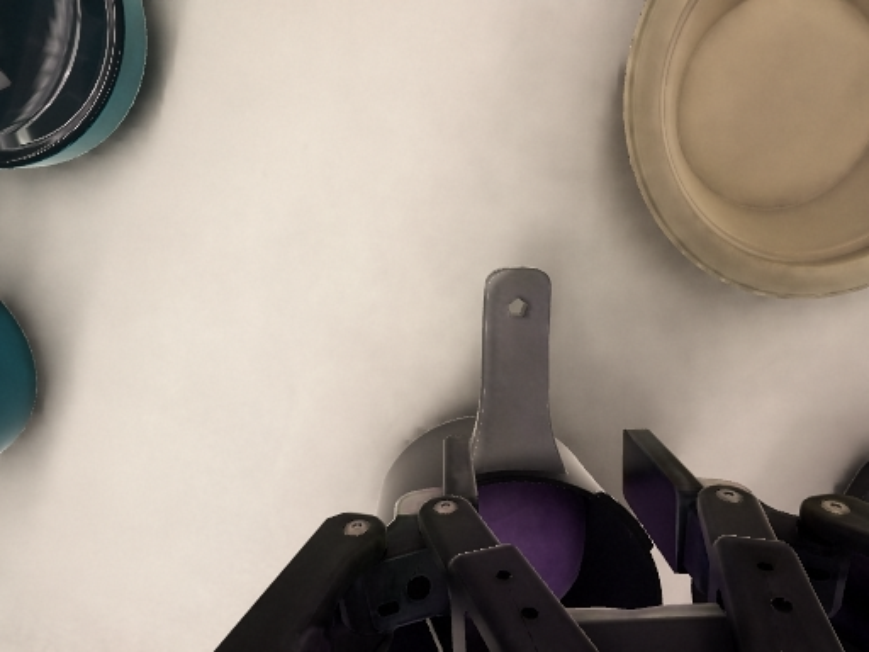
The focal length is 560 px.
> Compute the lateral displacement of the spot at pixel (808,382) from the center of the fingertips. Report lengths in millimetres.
Should be 151mm to the right.
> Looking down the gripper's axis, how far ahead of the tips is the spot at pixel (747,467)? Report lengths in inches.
Something like 4.2in.
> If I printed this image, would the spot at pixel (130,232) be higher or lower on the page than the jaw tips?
In the image, the spot at pixel (130,232) appears higher than the jaw tips.
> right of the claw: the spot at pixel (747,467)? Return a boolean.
true
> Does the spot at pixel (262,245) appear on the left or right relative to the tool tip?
It's left for the spot at pixel (262,245).
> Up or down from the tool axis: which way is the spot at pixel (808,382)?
In the gripper's frame, the vertical direction toward the spot at pixel (808,382) is down.
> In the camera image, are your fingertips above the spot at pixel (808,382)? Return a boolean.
False.
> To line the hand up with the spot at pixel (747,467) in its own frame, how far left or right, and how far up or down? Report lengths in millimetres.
The gripper should go 127mm to the right and 58mm down.
